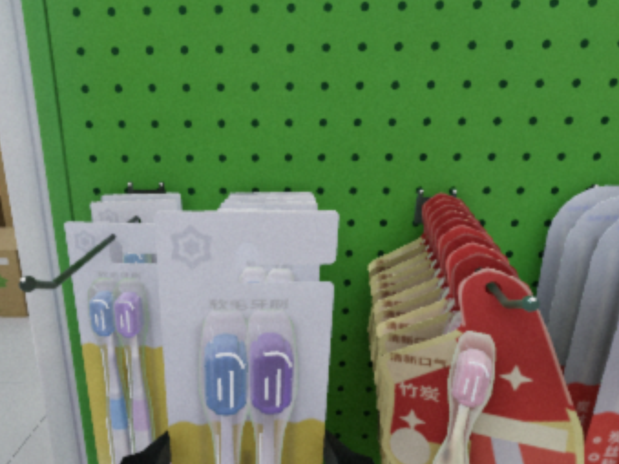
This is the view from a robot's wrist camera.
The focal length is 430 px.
Am I right that the point at x=404, y=413 is closer to the camera than the point at x=398, y=61, or not? -> Yes
Give the depth of the point at x=134, y=75 relative to the camera. Use a full sentence. -> The distance from the camera to the point at x=134, y=75 comes out to 304 millimetres.
Depth reading at the point at x=287, y=309? Use a full sentence. -> Measured from the camera, the point at x=287, y=309 is 154 millimetres away.
Say how far the point at x=134, y=75 is from the point at x=287, y=309. Use a full sentence. -> The estimated distance from the point at x=287, y=309 to the point at x=134, y=75 is 239 millimetres.
